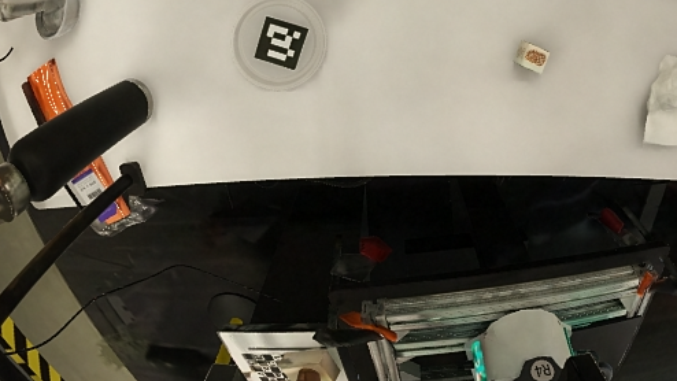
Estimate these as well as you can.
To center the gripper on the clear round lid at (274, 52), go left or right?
left
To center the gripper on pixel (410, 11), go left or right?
right
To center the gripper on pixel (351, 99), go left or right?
left
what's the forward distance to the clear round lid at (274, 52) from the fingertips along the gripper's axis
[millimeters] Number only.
380
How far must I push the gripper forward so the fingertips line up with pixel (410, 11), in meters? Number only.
0.369
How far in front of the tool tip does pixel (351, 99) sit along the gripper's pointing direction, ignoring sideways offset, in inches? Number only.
15.5
